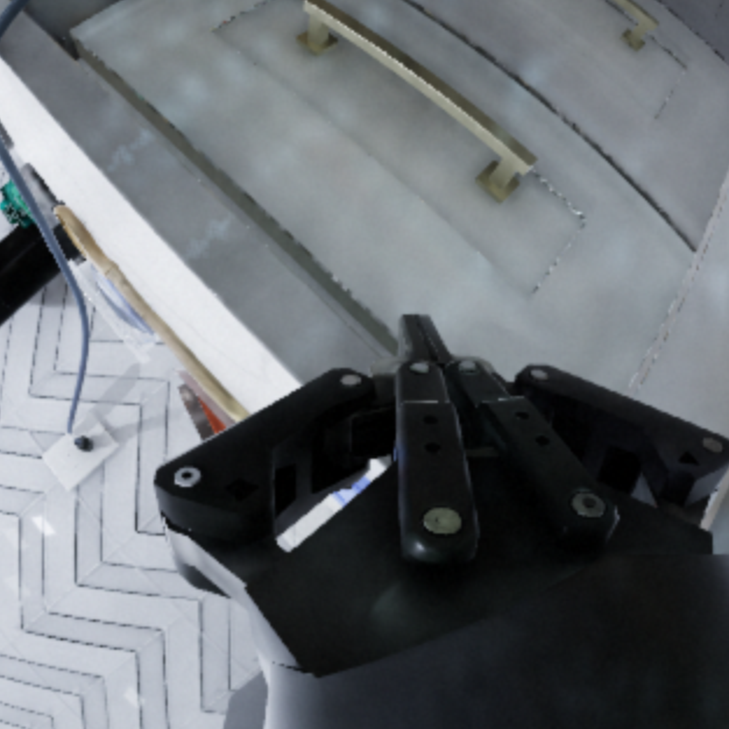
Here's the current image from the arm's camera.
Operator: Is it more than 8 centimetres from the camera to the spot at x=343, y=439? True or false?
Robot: true
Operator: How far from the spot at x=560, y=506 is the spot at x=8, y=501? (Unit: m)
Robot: Best guess: 0.901 metres.
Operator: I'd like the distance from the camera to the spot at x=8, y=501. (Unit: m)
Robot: 0.685 metres, roughly.
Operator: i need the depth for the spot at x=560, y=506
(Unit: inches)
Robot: 3.0 inches or so.
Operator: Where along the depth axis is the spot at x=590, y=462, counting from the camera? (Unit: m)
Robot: Around 0.116 metres.
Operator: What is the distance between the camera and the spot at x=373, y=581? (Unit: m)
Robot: 0.071 metres from the camera.
